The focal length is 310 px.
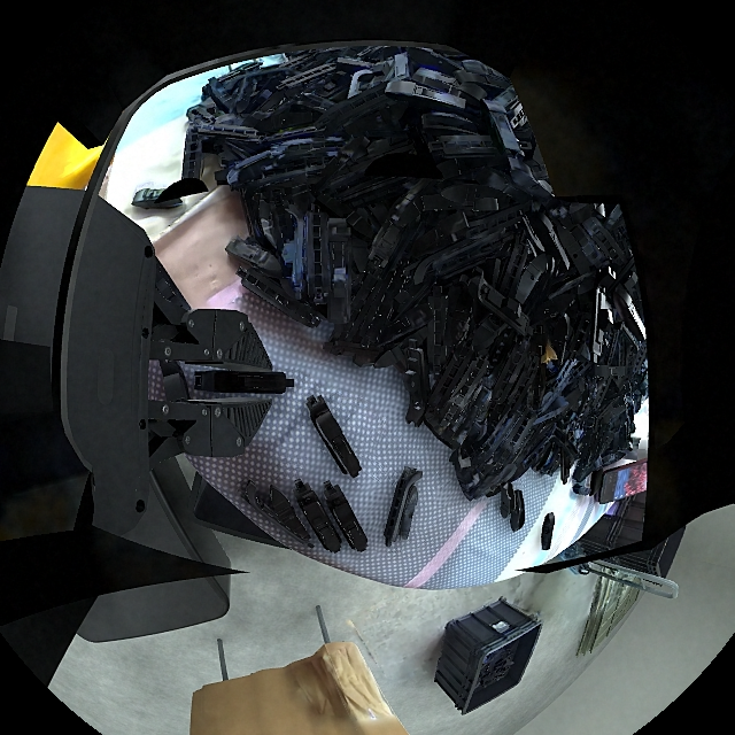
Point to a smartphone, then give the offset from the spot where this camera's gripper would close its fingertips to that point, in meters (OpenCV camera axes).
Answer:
(626, 486), offset (0.512, 0.188, 0.167)

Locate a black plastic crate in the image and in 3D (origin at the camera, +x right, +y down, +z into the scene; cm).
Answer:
(502, 643), at (61.7, 126.3, 93.4)

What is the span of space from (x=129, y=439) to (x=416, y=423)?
0.23 metres

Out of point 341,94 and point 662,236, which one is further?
point 341,94

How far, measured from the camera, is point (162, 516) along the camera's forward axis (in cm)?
56.4

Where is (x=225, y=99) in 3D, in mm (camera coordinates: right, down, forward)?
(-136, -257, 199)

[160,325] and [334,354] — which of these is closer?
[160,325]

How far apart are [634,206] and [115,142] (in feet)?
0.15

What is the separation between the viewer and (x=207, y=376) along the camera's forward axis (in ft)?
0.68

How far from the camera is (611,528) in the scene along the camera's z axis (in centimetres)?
114.8

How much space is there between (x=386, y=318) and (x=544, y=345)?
14.8 centimetres

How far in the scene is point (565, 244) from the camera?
0.20 metres

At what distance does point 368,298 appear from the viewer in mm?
239

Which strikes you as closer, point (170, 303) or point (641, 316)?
point (170, 303)

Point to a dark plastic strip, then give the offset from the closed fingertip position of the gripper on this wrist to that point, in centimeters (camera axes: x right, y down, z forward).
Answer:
[397,498], offset (10.4, 10.4, 5.6)

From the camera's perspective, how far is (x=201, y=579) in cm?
57.8

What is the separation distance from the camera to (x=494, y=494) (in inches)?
11.78

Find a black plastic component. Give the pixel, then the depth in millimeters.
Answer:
[350,465], 235 millimeters

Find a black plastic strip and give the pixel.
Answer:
(323, 409)

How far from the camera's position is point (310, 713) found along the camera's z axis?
0.39m

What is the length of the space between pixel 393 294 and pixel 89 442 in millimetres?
214

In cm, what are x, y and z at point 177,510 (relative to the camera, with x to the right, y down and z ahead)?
(-46.4, 34.9, 61.0)
